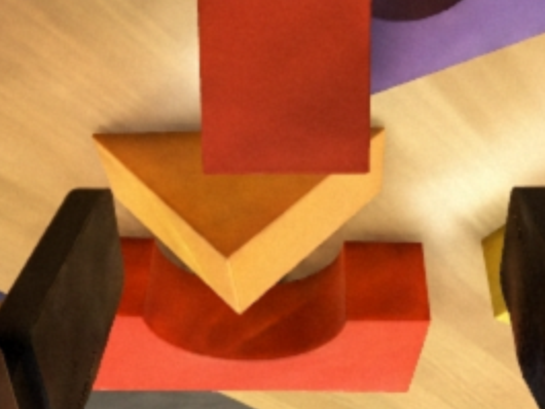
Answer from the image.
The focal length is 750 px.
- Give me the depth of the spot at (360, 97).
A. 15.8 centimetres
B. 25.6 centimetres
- A
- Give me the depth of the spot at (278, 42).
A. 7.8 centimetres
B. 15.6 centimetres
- B
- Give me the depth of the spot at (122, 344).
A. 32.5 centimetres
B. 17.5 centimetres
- A
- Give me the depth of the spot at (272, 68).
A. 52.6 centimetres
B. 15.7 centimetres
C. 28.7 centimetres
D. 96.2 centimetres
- B
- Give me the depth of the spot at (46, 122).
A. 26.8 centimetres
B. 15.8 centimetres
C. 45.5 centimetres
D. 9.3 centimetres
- A
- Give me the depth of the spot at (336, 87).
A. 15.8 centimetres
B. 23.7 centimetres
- A
